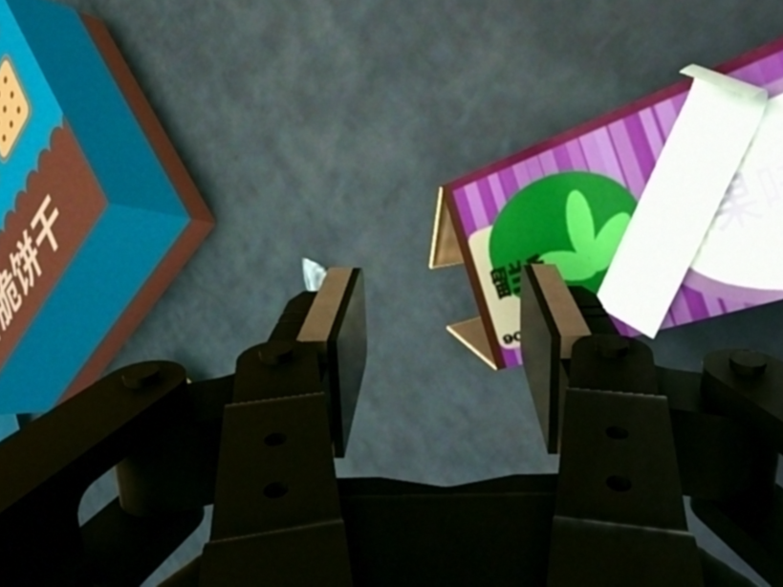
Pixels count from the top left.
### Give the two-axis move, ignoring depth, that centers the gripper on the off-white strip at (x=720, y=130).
Approximately 65 millimeters right and 34 millimeters up.

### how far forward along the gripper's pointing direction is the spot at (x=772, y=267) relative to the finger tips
Looks like 18 millimeters.

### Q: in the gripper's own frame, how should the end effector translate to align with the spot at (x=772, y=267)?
Adjust 75 millimeters right and 5 millimeters up.

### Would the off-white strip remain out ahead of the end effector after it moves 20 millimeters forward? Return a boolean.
True

